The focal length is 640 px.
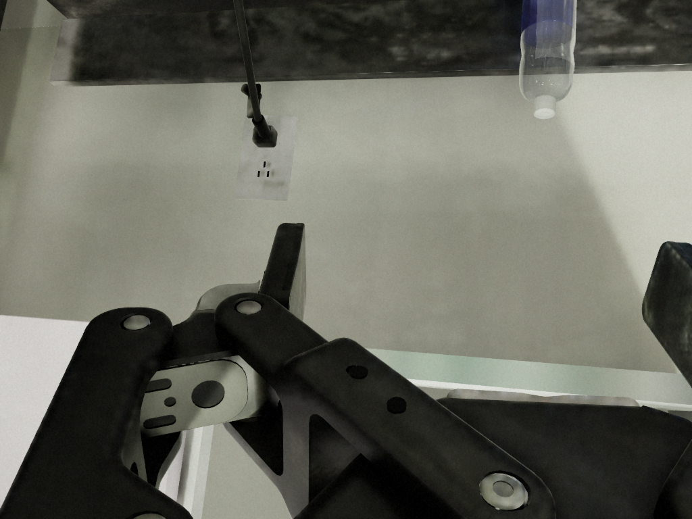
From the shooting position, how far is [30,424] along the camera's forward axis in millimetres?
465

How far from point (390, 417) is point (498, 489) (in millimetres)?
17

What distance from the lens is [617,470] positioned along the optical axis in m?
0.086

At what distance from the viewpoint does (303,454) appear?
99 mm

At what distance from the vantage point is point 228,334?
0.359 feet

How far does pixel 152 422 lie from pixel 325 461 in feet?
0.108

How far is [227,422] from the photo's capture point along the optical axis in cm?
11.9

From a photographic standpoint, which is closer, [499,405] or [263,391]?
[499,405]

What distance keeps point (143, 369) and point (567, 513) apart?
64 mm

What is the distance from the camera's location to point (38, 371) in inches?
18.64

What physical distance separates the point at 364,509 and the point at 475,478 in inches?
0.57

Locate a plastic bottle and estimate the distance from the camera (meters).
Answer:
(554, 24), 0.674 meters

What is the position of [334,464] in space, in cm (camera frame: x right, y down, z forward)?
(-0.2, 3.3, 10.3)

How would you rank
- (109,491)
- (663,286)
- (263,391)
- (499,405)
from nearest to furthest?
(109,491)
(499,405)
(263,391)
(663,286)

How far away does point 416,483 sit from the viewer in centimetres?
7.7

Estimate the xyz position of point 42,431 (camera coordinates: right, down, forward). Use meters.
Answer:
(-0.040, 0.023, 0.085)

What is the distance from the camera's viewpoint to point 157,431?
11.3cm

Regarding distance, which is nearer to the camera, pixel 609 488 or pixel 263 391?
pixel 609 488
